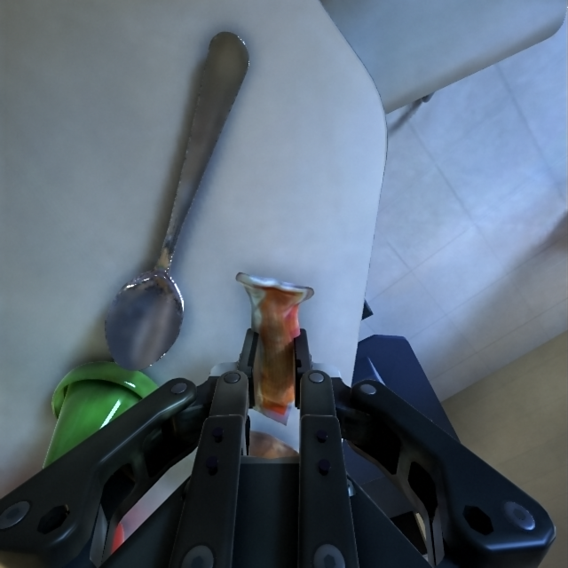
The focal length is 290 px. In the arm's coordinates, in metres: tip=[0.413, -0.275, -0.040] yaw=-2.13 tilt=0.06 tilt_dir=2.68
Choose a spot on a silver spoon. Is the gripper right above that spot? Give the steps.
Silver spoon: at (147, 313)
Where the gripper would land: (277, 323)
Offset right in the image ~ -0.074 m
Offset up in the image ~ 0.010 m
Image right, in the arm's axes = (cos(yaw), sin(yaw)) = (cos(-2.13), sin(-2.13)) = (-0.531, -0.848)
Image up, in the arm's axes = (-sin(yaw), cos(yaw)) = (0.848, -0.531)
Move = offset right * image right + offset up * image up = -0.074 * (-0.531, -0.848) + 0.010 * (0.848, -0.531) = (0.048, 0.057) m
New position = tip + move = (0.413, -0.275) + (0.048, 0.057) = (0.461, -0.218) m
Distance to move = sqrt(0.048**2 + 0.057**2) = 0.075 m
Lined up (within 0.02 m)? 0.075 >= 0.02, so no
